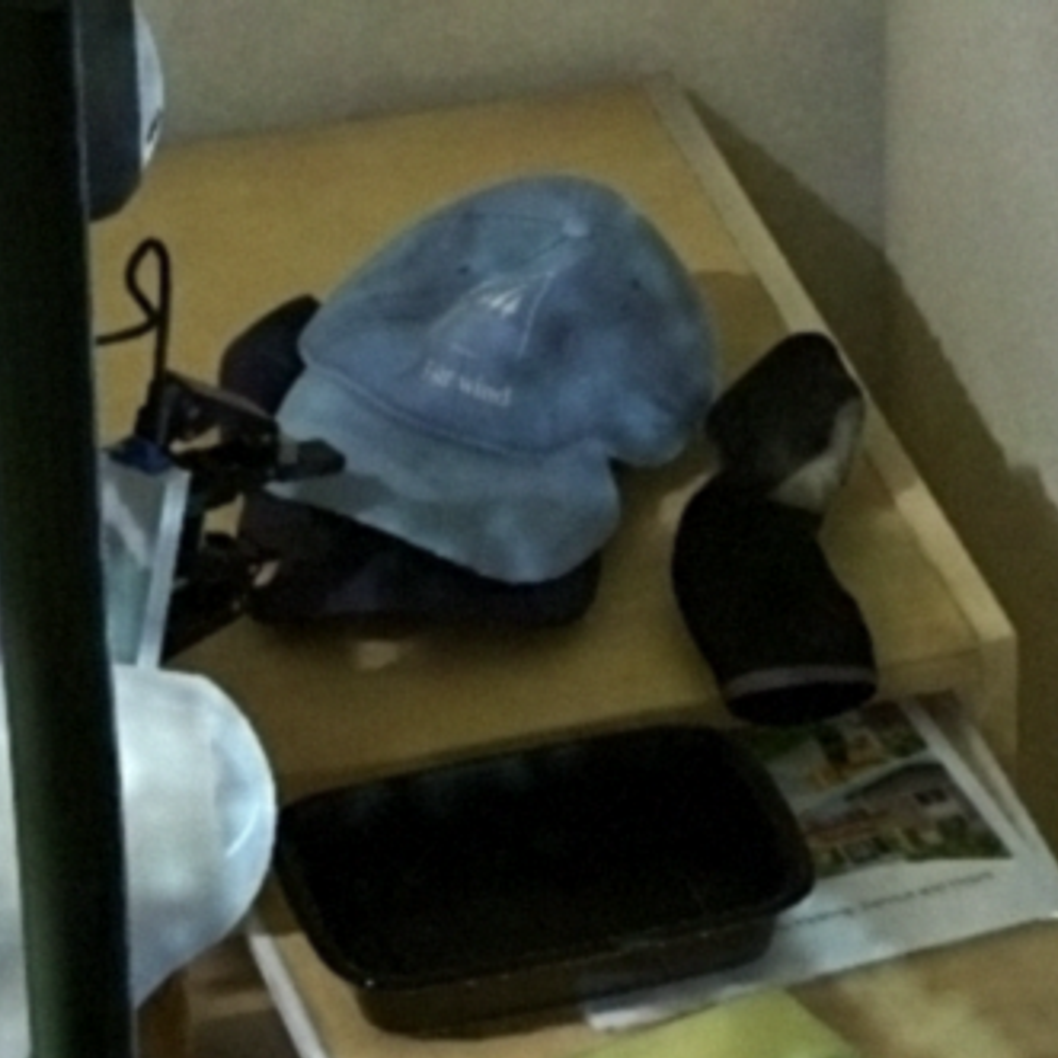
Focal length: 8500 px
[request] Next: overall length of the black tray near (509, 928). [feet] Digits only.
[reply] 0.7
[request] Please give distance of the black tray near (509, 928) from the light blue cap near (557, 324). [feet] Digits only.
[reply] 1.1
[request] How far away from the viewer does the light blue cap near (557, 324) sit (feet)? Digits only.
[reply] 12.6
